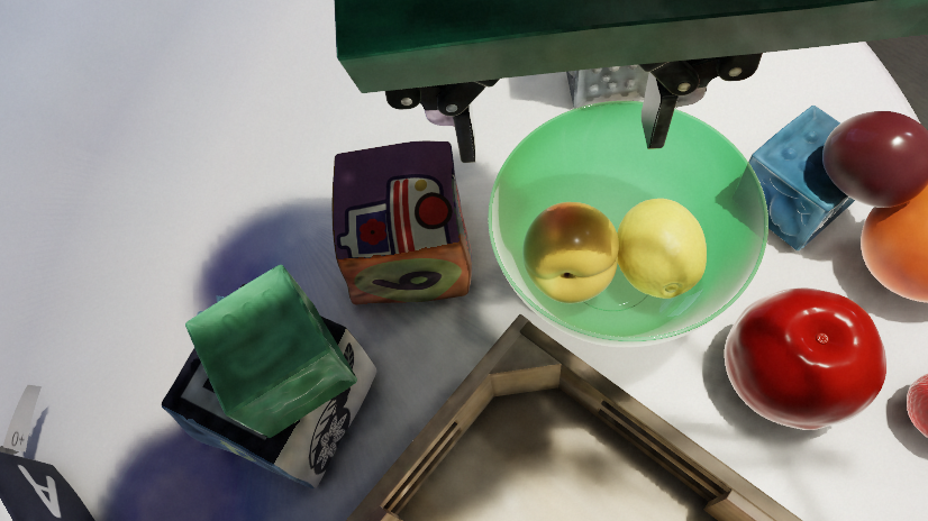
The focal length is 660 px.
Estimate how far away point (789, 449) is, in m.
0.373
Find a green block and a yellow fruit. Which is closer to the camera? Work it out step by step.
Green block: pixel (258, 375), depth: about 30.0 cm
Yellow fruit: pixel (670, 230), depth: about 38.5 cm
Depths: 30.0 < 38.5
Closer: green block
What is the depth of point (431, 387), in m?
0.418
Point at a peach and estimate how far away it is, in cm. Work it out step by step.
Pixel: (583, 244)
Opposite edges: (570, 202), (570, 304)
Size in pixels = 304 - 202 = 102 px
Real size: about 6.3 cm
Depth = focal length * real size / size in pixels = 660 * 6.3 / 102 = 40.8 cm
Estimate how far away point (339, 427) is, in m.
0.397
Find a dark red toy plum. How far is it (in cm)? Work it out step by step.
Pixel: (897, 155)
Opposite edges: (844, 121), (919, 195)
Size in pixels = sqrt((919 - 844)^2 + (195 - 121)^2) = 105 px
Real size: about 5.4 cm
Depth = focal length * real size / size in pixels = 660 * 5.4 / 105 = 33.9 cm
